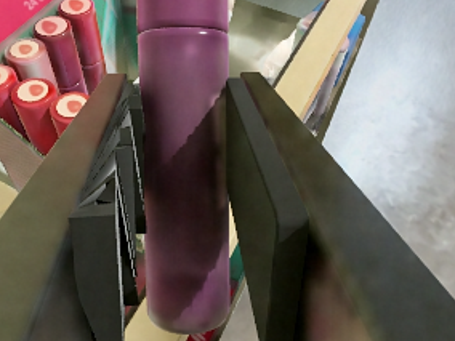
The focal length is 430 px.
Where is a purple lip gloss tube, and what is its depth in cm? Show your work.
Pixel: (170, 248)
Edges: (183, 27), (183, 334)
Size in pixels = 334 - 27 = 307 px
Actual size: about 5.5 cm
Depth = focal length * actual size / size in pixels = 430 * 5.5 / 307 = 7.7 cm
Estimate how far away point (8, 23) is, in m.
0.183
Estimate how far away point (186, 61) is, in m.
0.073
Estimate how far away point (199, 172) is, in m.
0.076
